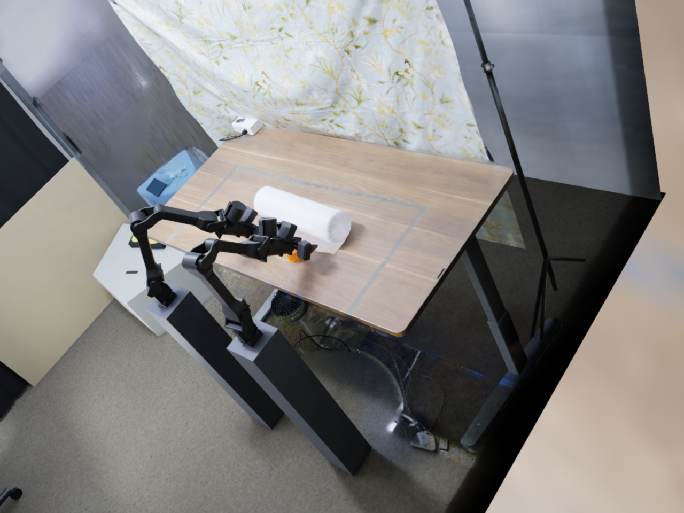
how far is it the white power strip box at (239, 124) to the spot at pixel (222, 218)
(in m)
0.89 m
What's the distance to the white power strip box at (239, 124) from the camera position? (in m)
3.30 m
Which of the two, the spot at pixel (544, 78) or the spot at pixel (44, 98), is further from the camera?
the spot at pixel (44, 98)
